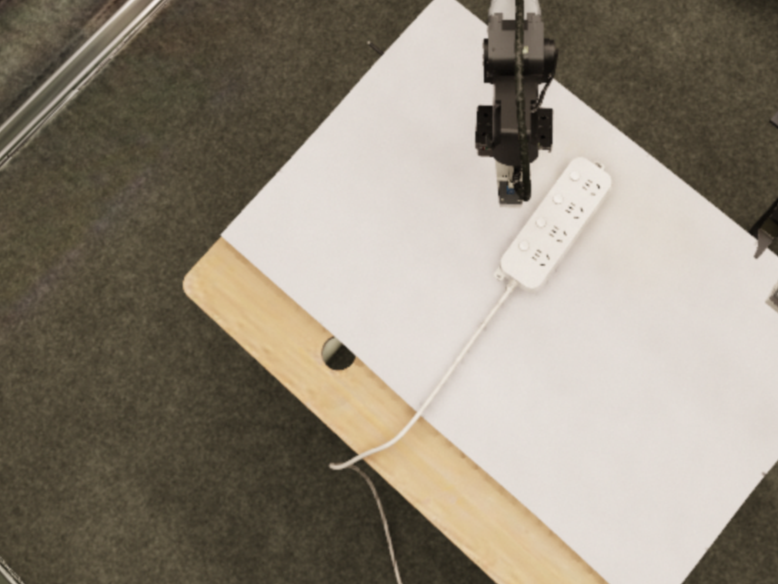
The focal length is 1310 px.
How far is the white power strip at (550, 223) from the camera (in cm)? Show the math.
Real size ≈ 6.9 cm
Edges: (535, 212), (574, 241)
Size in pixels = √((574 − 535)² + (241 − 212)²) = 49 px
Depth = focal length × real size / size in pixels = 1310 × 6.9 / 49 = 184.5 cm
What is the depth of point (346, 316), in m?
1.890
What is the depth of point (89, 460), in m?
2.522
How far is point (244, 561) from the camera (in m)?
2.447
